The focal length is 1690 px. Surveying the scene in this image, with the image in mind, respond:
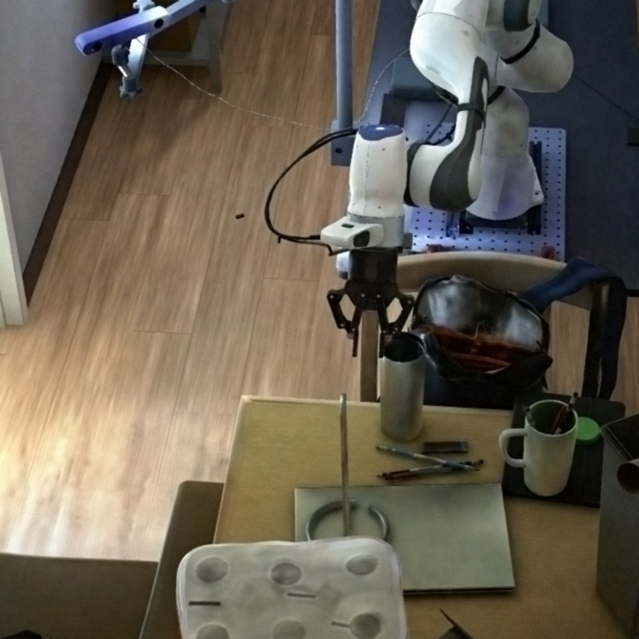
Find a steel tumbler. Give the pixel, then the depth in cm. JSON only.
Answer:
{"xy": [401, 423], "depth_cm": 290.7}

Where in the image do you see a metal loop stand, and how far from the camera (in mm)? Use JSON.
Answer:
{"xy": [346, 517], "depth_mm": 2699}

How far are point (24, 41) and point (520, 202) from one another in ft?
5.10

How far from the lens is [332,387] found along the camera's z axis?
4.16m

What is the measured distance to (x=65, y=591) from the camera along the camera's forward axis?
3.08 meters

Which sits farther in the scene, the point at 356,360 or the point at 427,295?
the point at 356,360

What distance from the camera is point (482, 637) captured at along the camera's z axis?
2617mm

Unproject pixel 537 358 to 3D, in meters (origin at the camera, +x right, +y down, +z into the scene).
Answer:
(0.389, 0.069, 3.014)

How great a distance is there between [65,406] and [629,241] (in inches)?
59.71

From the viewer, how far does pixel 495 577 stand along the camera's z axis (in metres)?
2.68

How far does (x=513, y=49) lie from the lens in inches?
118.84

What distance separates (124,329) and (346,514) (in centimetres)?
175.4

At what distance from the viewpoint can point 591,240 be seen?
3328mm

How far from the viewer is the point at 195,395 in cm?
414.9

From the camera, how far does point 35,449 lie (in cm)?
401.8

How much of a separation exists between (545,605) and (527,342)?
1.934ft

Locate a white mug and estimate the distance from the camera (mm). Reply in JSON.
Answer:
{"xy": [552, 469], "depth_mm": 2767}

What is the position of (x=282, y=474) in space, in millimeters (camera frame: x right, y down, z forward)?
(-63, 265, 2884)

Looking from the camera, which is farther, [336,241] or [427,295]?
[427,295]

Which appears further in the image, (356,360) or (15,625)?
(356,360)
